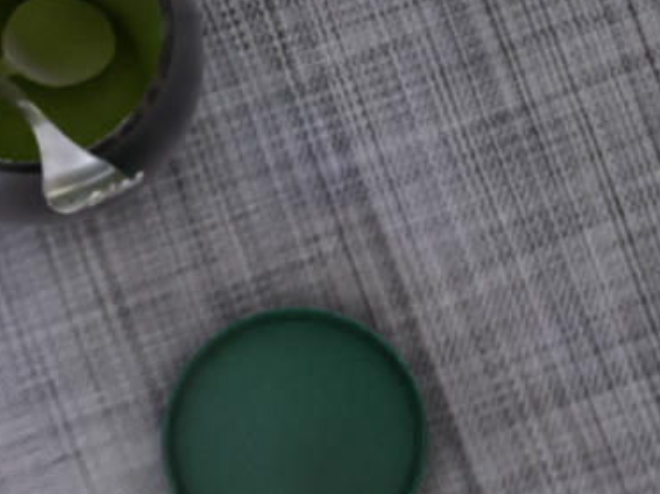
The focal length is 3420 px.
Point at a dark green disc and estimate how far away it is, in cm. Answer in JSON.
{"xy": [301, 484], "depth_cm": 112.1}
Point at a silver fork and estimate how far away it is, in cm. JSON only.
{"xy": [62, 190], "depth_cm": 100.9}
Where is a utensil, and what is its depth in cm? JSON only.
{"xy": [69, 25], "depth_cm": 112.2}
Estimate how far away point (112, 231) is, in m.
1.133
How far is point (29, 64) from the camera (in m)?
1.100
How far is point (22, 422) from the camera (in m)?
1.129
